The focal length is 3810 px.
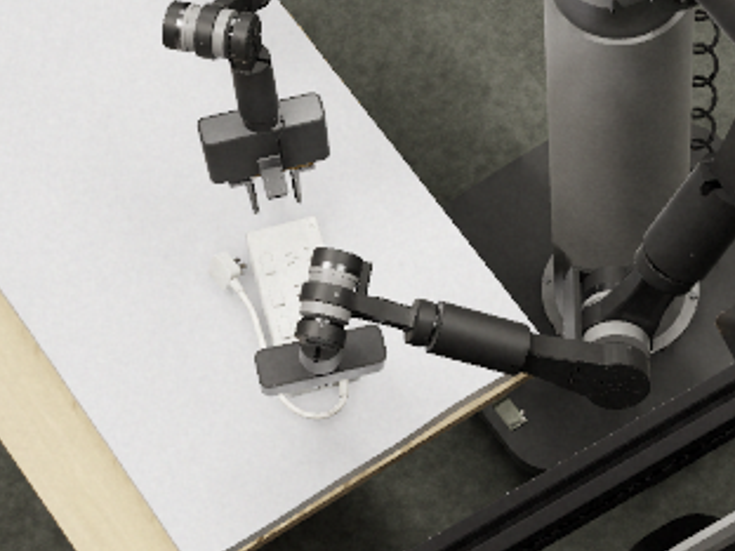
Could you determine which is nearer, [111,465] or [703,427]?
[703,427]

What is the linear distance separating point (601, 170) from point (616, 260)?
0.755 feet

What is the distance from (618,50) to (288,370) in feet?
1.850

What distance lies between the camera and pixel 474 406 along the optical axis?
14.676 feet

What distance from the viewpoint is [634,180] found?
472.5cm

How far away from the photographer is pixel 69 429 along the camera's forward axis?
4490 mm

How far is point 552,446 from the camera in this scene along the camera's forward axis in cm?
507.8

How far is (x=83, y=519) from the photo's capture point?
443.4 cm

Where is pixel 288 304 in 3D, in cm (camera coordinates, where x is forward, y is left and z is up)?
(450.0, 9.3, -3.5)

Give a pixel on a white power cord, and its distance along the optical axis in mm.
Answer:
(227, 276), 4518 mm

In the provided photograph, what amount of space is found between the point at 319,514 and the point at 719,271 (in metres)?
0.640

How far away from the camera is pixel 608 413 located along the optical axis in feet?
16.717

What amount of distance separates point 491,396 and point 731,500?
70.4 cm

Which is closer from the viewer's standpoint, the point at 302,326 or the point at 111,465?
the point at 302,326

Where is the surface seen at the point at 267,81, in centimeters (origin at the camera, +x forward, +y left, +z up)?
(431.3, 11.3, 22.0)

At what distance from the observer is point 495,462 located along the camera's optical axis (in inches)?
201.59

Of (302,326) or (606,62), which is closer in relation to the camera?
(302,326)

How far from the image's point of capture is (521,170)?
527.8cm
